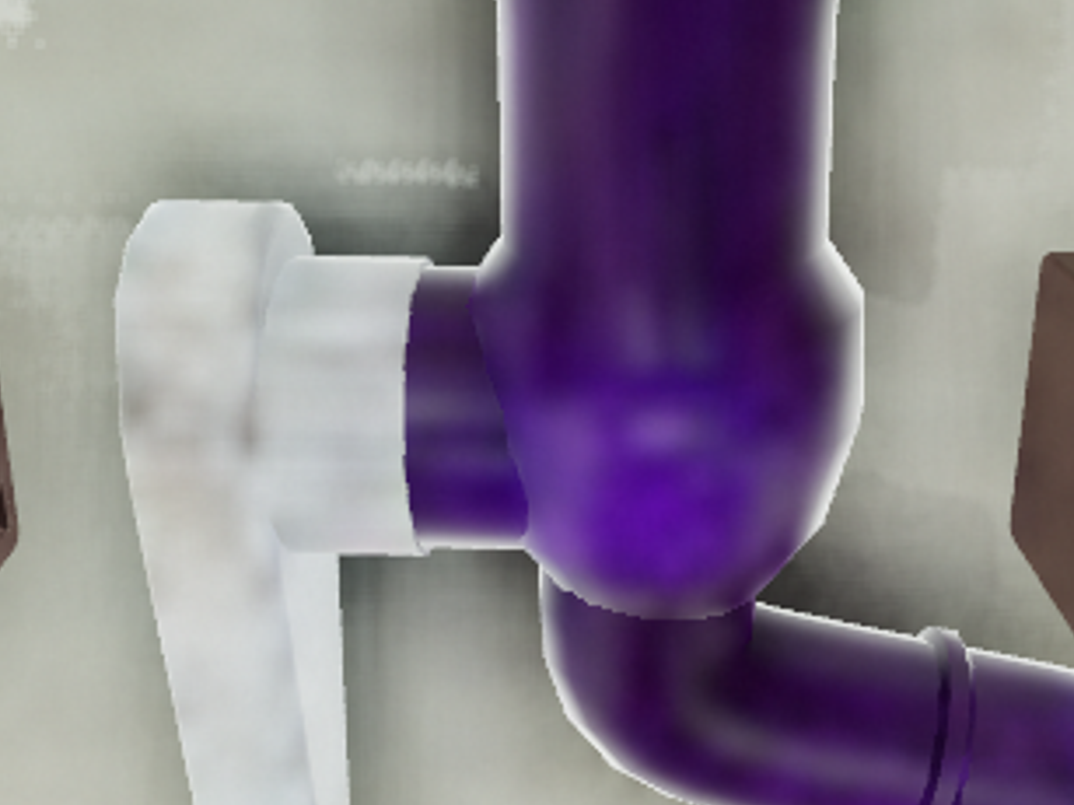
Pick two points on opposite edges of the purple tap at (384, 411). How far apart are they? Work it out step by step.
True span ≈ 5.0 cm
Edges: (126, 464), (863, 313)
Span in the image = √((863 - 126)² + (464 - 313)²) = 752 px
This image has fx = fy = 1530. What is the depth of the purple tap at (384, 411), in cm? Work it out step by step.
Distance from the camera = focal length × true span / span in the image = 1530 × 5.0 / 752 = 10.2 cm
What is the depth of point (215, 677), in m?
0.111
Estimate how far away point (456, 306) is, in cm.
10.4
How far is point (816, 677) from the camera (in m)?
0.114
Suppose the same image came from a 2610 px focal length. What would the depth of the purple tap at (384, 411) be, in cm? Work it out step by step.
Distance from the camera = focal length × true span / span in the image = 2610 × 5.0 / 752 = 17.4 cm
